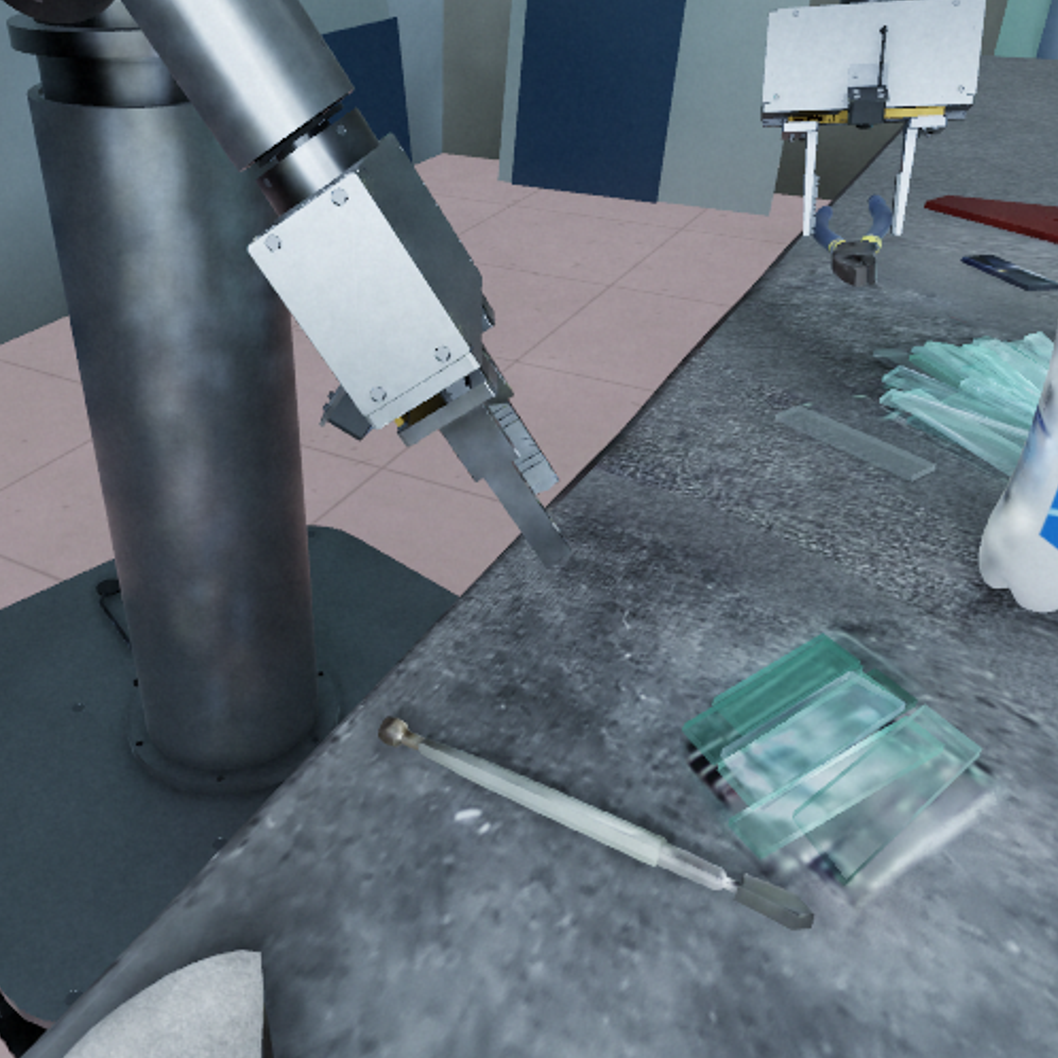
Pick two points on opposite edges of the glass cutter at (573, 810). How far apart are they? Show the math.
True span ≈ 16.5 cm
Edge pixels: (421, 741), (813, 920)
Span in pixels = √((813 − 421)² + (920 − 741)²) = 431 px
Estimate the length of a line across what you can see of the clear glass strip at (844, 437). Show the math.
True span ≈ 10.4 cm
Edge pixels: (784, 411), (925, 473)
Span in pixels = √((925 − 784)² + (473 − 411)²) = 154 px
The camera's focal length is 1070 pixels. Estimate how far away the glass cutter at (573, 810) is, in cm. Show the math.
Depth = focal length × true span ÷ span in pixels = 1070 × 16.5 ÷ 431 = 41.0 cm
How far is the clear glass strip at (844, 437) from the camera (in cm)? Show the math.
Depth = focal length × true span ÷ span in pixels = 1070 × 10.4 ÷ 154 = 72.3 cm
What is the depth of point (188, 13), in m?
0.356
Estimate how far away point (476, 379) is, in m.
0.364
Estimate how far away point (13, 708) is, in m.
1.010
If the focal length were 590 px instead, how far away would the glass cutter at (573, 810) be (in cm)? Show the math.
Depth = focal length × true span ÷ span in pixels = 590 × 16.5 ÷ 431 = 22.6 cm
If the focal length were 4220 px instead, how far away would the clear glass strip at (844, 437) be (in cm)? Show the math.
Depth = focal length × true span ÷ span in pixels = 4220 × 10.4 ÷ 154 = 285.0 cm
